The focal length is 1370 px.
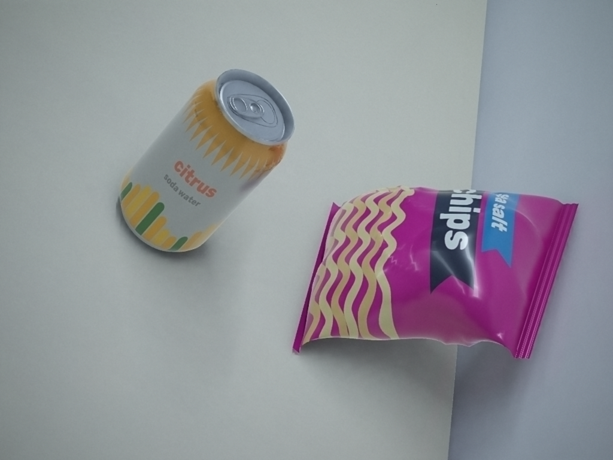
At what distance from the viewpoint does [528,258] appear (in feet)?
2.877

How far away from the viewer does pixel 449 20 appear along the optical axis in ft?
4.085

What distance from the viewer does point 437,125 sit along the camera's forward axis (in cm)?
112.9

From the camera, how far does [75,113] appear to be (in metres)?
0.880

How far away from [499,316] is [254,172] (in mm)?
176

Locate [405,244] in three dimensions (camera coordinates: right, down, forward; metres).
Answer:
(0.062, 0.009, 0.861)

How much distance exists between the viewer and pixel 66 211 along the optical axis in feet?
2.708

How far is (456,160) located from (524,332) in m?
0.290

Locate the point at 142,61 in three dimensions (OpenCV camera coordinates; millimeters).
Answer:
(-114, -117, 951)

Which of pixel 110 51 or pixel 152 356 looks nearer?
pixel 152 356

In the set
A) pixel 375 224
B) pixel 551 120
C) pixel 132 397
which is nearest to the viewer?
pixel 132 397

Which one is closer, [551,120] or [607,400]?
[607,400]

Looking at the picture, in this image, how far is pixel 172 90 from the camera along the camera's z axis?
0.952 m

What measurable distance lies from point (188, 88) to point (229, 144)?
0.633 feet

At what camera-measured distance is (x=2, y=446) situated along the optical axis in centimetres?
70.3

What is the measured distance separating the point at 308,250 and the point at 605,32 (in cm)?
30.2

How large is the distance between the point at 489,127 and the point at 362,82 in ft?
0.401

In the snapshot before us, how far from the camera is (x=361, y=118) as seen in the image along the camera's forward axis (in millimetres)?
1069

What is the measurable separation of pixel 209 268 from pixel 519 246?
19.7cm

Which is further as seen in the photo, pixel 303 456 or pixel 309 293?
pixel 309 293

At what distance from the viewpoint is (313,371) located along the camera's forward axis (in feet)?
2.858

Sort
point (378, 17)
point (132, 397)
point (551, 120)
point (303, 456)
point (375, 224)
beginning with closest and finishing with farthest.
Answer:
point (132, 397) < point (303, 456) < point (375, 224) < point (551, 120) < point (378, 17)

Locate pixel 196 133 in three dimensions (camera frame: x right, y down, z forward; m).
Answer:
(-0.063, -0.055, 0.787)
